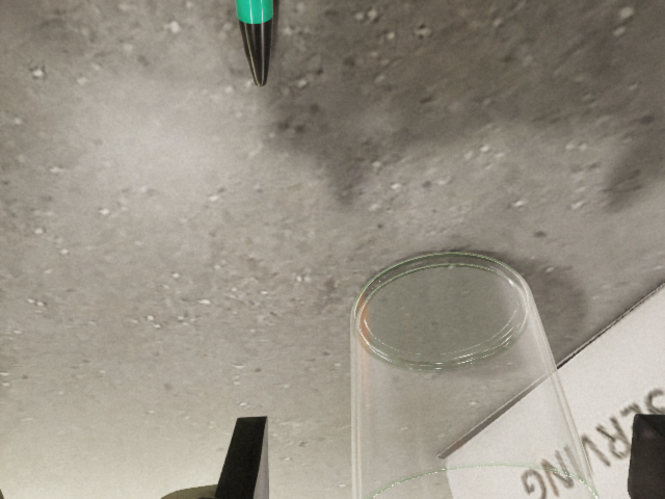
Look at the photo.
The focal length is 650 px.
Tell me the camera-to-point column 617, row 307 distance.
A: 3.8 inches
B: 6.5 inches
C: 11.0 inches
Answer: C
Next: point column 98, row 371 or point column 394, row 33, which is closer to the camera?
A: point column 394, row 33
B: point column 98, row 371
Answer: A
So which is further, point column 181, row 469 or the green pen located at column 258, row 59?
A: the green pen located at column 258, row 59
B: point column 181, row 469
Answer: B
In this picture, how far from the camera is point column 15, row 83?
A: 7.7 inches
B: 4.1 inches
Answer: A
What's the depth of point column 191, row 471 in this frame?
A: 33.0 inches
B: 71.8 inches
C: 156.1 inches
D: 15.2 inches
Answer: D
